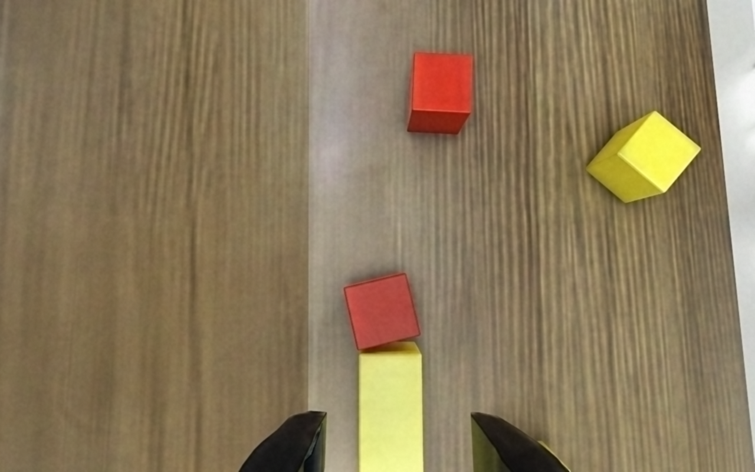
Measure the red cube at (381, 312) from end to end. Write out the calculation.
Real span ≈ 2.9 cm
Edges: (373, 279), (389, 342)
Span in pixels = √((389 − 373)² + (342 − 279)²) = 65 px
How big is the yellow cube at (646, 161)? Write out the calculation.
Real span ≈ 4.0 cm
Edges: (614, 134), (672, 183)
Span in pixels = √((672 − 614)² + (183 − 134)²) = 76 px
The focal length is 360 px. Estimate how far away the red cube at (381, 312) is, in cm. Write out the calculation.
Distance from the camera = focal length × real span / span in pixels = 360 × 2.9 / 65 = 16.1 cm
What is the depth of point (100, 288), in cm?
19.1
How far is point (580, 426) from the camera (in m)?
0.186
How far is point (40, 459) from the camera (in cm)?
18.3
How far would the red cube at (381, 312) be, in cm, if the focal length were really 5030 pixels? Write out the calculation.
Distance from the camera = focal length × real span / span in pixels = 5030 × 2.9 / 65 = 224.4 cm
